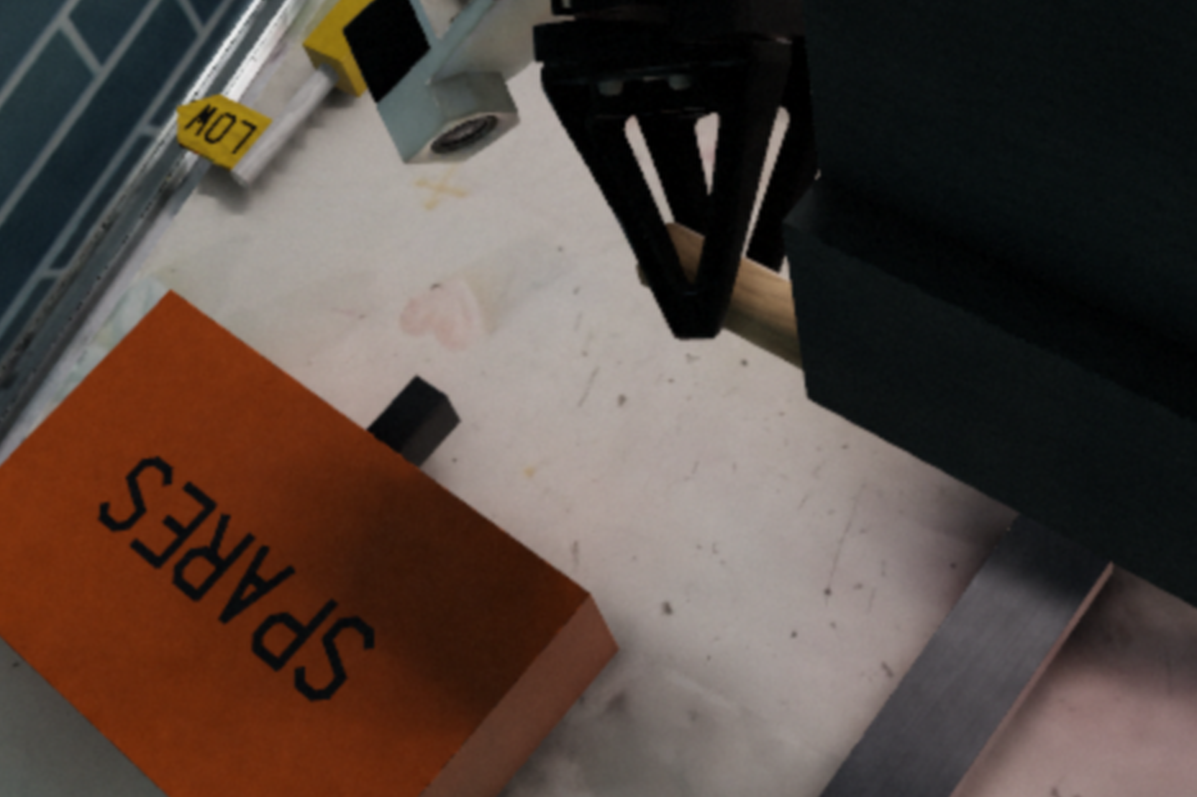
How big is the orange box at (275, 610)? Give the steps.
Real span ≈ 17.4 cm
Opposite edges: (131, 762), (458, 418)
Apparent span = sqrt((458 - 131)^2 + (762 - 418)^2) = 475 px
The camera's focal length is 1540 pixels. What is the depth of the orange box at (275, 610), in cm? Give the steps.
Distance = focal length * real span / apparent span = 1540 * 17.4 / 475 = 56.4 cm
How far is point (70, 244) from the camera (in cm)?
74.4
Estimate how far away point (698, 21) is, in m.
0.361
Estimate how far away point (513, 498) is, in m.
0.590
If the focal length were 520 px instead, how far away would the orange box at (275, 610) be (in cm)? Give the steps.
Distance = focal length * real span / apparent span = 520 * 17.4 / 475 = 19.0 cm
